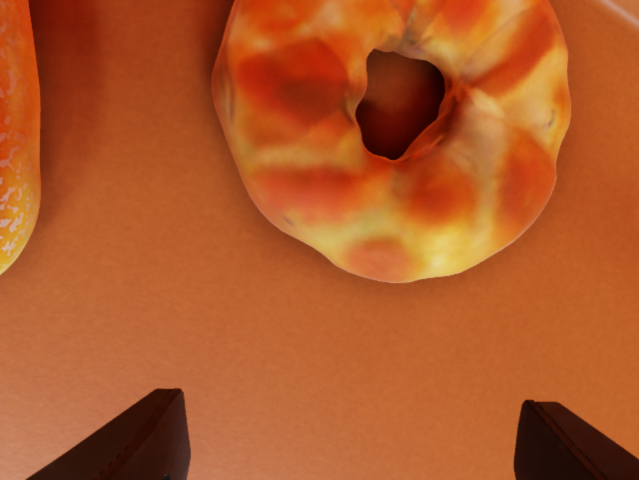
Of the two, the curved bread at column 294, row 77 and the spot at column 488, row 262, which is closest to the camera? the curved bread at column 294, row 77
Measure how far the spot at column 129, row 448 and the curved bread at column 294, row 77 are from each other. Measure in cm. 10.7 cm
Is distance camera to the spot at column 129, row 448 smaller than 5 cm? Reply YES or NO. NO
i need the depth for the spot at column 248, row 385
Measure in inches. 7.2 in
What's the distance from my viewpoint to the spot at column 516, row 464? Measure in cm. 9.7 cm
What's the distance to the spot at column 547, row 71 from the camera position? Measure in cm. 17.8 cm
